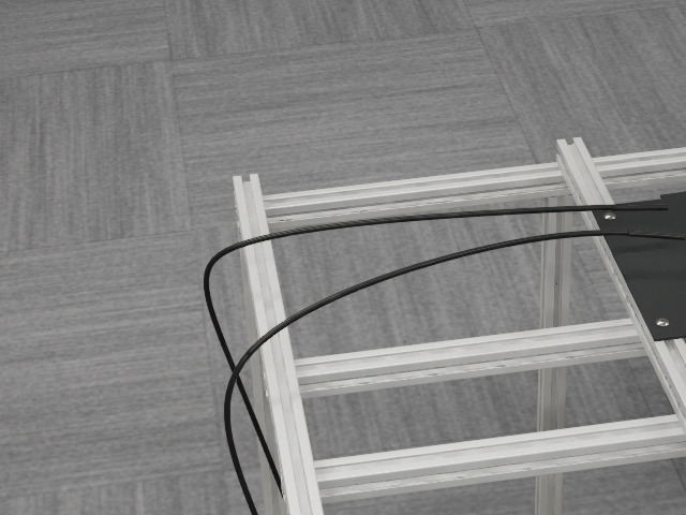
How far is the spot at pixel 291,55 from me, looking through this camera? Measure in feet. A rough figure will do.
9

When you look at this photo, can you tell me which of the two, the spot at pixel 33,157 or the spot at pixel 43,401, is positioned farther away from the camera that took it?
spot at pixel 33,157

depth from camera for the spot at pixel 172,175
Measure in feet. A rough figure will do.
8

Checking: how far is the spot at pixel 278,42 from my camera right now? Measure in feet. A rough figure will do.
9

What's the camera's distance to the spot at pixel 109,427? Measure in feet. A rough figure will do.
7

